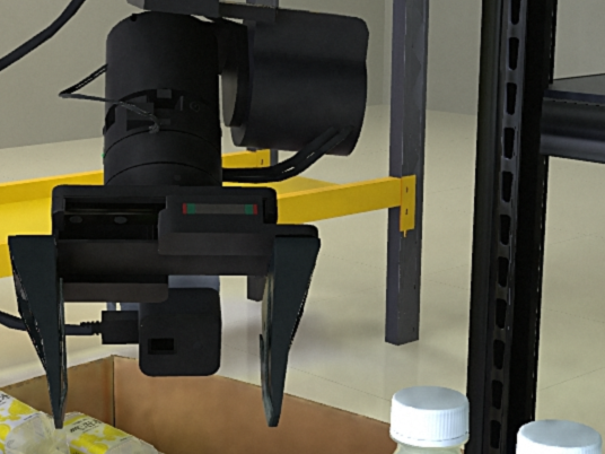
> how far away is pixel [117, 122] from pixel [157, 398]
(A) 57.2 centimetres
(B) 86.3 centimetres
B
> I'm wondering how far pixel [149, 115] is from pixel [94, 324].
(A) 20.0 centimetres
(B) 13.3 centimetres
B
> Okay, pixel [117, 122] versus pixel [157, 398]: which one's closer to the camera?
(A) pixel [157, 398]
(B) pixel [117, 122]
B
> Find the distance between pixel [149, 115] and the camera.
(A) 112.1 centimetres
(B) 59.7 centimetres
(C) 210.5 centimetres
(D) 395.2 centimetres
B
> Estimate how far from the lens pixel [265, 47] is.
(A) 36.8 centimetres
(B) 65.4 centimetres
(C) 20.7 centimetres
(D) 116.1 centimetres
B
